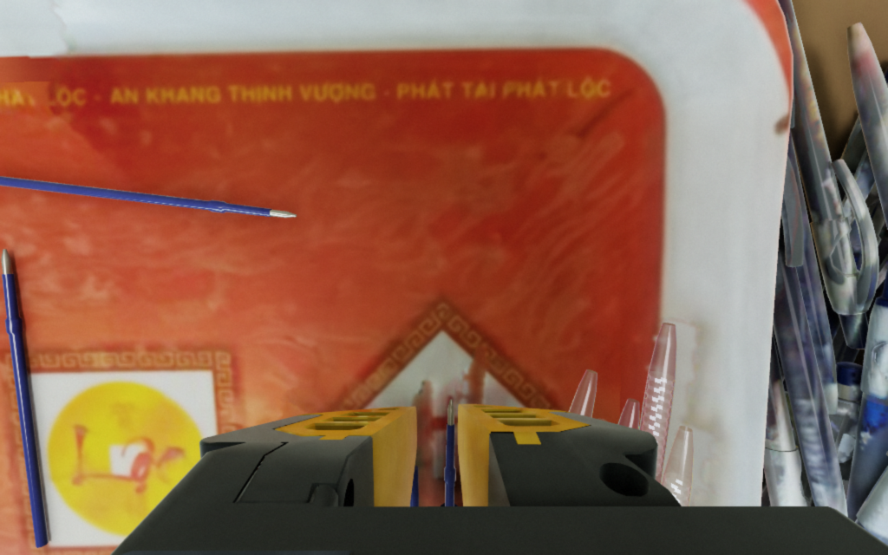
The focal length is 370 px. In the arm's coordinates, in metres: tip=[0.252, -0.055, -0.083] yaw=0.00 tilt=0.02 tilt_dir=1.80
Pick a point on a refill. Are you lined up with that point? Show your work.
Refill: pixel (10, 293)
Going straight down, the gripper lands at: (439, 407)
Offset right in the image ≈ -0.147 m
Offset up in the image ≈ 0.042 m
Image right, in the arm's axes = (cos(yaw), sin(yaw)) = (cos(0.00), sin(0.00)) = (1.000, 0.000)
Image up, in the arm's axes = (-sin(yaw), cos(yaw)) = (0.000, 1.000)
Move = offset right × image right + offset up × image up = -0.147 × (1.000, 0.000) + 0.042 × (0.000, 1.000) = (-0.147, 0.042) m
Goal = tip + move = (0.252, -0.055) + (-0.147, 0.042) = (0.105, -0.013) m
Length of the move = √((-0.147)² + 0.042²) = 0.153 m
Lined up (within 0.02 m)? 0.153 ≥ 0.02, so no
